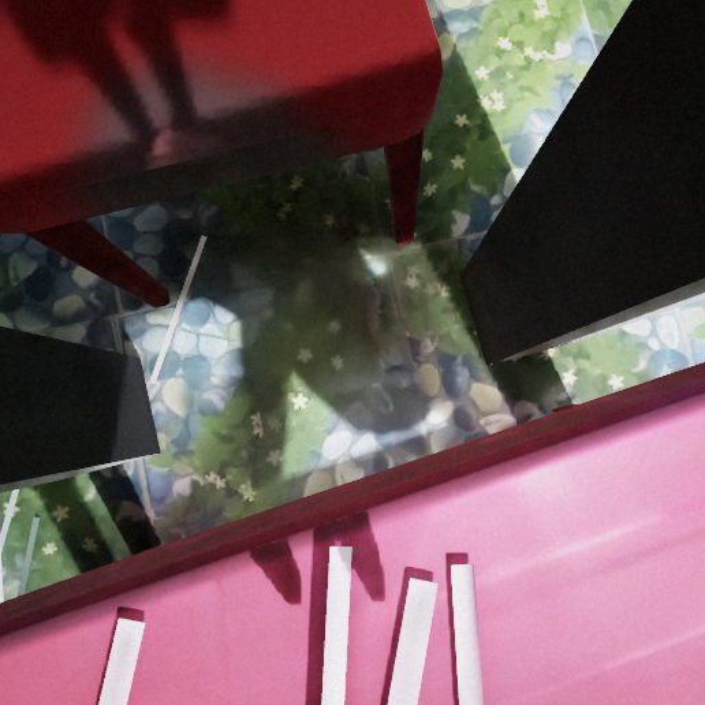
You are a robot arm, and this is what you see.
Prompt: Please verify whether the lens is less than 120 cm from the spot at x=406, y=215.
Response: Yes

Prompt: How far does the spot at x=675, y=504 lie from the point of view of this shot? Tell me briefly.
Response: 15.1 cm or so.

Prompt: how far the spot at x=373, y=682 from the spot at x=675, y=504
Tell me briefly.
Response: Estimated: 12.0 cm.

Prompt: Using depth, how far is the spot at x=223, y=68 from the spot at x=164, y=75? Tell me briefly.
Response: Approximately 4.2 cm.

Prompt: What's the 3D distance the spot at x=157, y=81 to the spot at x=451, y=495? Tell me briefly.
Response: About 35.6 cm.

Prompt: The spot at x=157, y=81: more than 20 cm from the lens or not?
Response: Yes

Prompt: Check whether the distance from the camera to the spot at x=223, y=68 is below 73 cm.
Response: Yes

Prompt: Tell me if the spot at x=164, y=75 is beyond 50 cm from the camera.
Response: No

